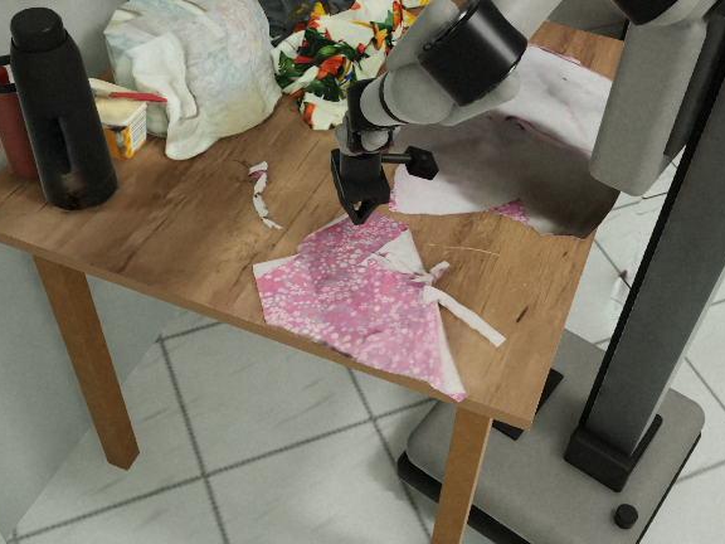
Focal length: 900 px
Kindly provide the distance between the tall black flask at [56, 95] and the long white fabric scrap at [258, 204]. Answer in feet. -> Roughly 1.1 feet.
Kindly provide the distance between the spot at pixel [283, 409] and the spot at pixel [164, 325]. Answer in feet. -> I'd say 1.2 feet.
Where along the depth axis is the tall black flask at [56, 95], counting from the camera in feet? -> 4.0 feet from the camera.
Please tell me the depth of the spot at pixel [122, 200] as seen from the camera. Answer in feet. -> Somewhere near 4.6 feet.
Find the distance between the long white fabric scrap at [258, 204] and the camera. Answer in feet. -> The camera is 4.6 feet from the long white fabric scrap at [258, 204].
